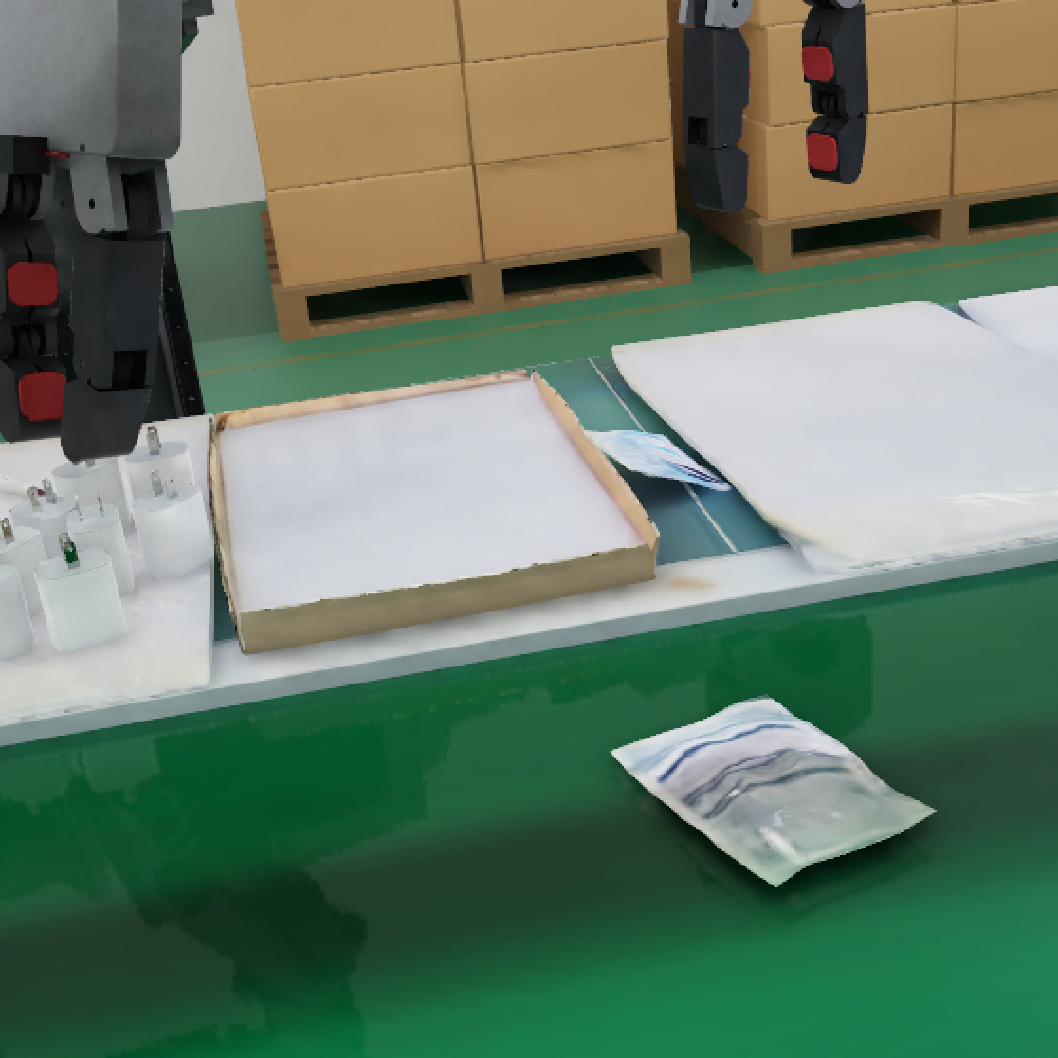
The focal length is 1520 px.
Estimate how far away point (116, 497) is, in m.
1.00
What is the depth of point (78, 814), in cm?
75.1
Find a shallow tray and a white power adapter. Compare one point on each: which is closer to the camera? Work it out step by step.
Shallow tray: at (330, 490), depth ≈ 102.9 cm
White power adapter: at (181, 510), depth ≈ 92.1 cm
Comparison: 92.1 < 102.9
Closer to the camera: white power adapter
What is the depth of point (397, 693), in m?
0.83
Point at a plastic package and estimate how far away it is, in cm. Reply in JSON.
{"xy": [793, 770], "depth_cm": 70.3}
